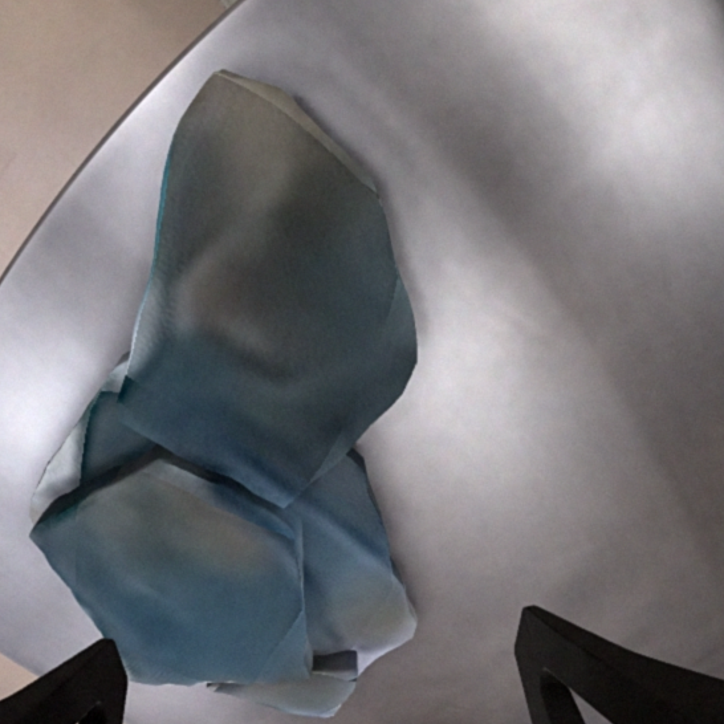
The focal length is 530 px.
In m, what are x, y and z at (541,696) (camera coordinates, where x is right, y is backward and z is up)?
(0.038, -0.087, -0.066)

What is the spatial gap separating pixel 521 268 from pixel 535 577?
0.147 meters

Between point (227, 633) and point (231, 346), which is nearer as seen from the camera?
point (231, 346)

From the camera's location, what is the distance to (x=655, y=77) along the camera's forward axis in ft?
0.449

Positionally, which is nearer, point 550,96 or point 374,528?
point 550,96

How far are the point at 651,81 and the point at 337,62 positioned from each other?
10.0 cm

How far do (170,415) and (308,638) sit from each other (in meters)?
0.129

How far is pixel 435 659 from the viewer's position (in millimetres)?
247

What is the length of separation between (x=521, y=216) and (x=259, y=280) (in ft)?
0.269

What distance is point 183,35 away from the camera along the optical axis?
79.5 cm

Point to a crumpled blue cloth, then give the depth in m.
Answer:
(241,434), 0.158 m

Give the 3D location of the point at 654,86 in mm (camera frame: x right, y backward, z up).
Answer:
(95, -138, 91)

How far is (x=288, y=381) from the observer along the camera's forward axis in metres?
0.153

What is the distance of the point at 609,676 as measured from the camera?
6.6 centimetres

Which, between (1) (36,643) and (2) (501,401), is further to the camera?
(1) (36,643)

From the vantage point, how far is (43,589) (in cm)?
21.1

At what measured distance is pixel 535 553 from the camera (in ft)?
0.712

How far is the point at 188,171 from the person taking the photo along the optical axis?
129 mm
